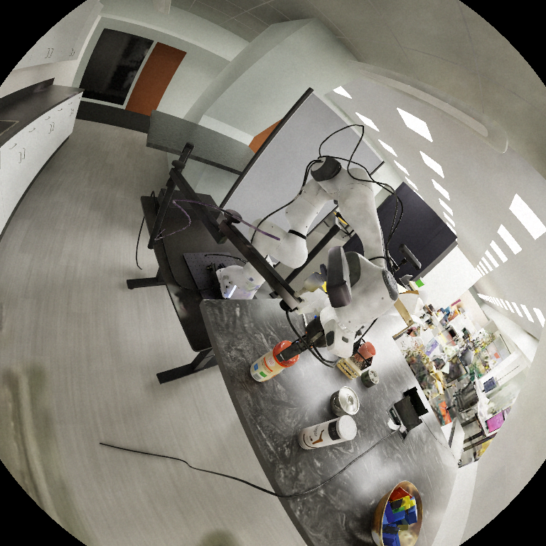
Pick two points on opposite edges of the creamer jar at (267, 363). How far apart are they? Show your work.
Actual size: about 7.3 cm
Edges: (262, 355), (275, 376)
Size in pixels = sqrt((275 - 262)^2 + (376 - 355)^2) = 25 px
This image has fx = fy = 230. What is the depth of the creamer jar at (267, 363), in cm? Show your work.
Distance = focal length * actual size / size in pixels = 230 * 7.3 / 25 = 67.2 cm
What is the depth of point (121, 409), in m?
1.00
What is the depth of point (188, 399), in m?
1.32
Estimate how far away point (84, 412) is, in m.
0.83
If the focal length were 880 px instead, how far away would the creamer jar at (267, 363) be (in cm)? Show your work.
Distance = focal length * actual size / size in pixels = 880 * 7.3 / 25 = 257.0 cm
